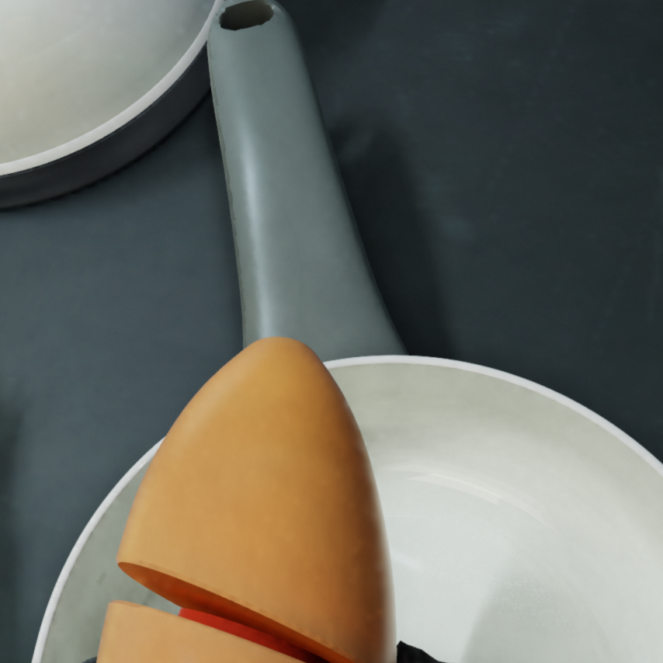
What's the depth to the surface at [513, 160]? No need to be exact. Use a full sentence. The depth of the surface at [513, 160] is 0.22 meters.
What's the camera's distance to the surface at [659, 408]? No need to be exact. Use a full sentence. The distance from the camera to the surface at [659, 408] is 0.19 meters.
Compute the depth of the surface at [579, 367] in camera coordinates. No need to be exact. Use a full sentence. In camera coordinates, the surface at [579, 367] has a depth of 0.20 meters.
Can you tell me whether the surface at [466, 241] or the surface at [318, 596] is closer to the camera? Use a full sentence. Of the surface at [466, 241] and the surface at [318, 596], the one in front from the camera's view is the surface at [318, 596].
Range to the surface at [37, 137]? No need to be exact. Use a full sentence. The estimated depth of the surface at [37, 137] from the camera is 0.22 meters.
